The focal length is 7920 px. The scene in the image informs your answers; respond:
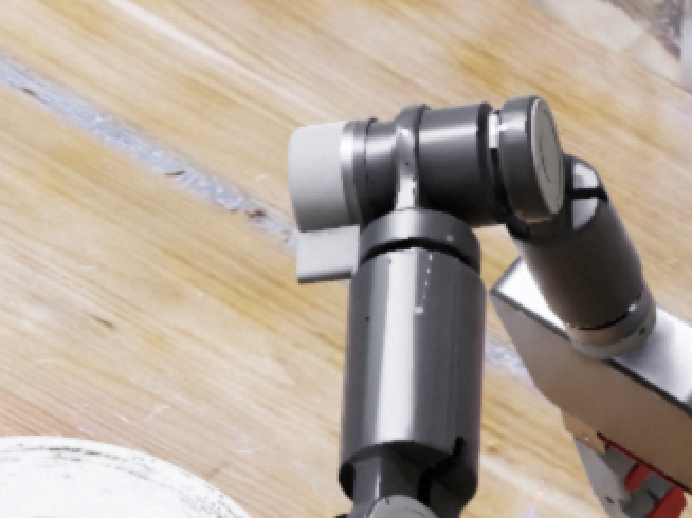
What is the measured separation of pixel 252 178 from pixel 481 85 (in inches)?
6.57

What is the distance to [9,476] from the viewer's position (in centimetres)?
433.1

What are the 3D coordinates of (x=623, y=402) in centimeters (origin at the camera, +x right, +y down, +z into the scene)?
(13.7, 7.1, 393.1)

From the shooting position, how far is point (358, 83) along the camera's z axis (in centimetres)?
464.9

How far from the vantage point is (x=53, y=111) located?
15.129 feet

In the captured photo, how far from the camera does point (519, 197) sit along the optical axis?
3.758m

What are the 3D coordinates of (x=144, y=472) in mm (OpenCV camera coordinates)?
(-110, 117, 4332)

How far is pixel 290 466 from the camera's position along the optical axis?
171.84 inches

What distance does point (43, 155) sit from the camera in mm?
4577

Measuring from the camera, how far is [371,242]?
3.746 metres

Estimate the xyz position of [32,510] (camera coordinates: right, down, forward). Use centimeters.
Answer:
(-17.1, 13.7, 431.7)

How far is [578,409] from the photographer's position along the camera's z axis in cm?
399.7

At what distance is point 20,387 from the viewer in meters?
4.406
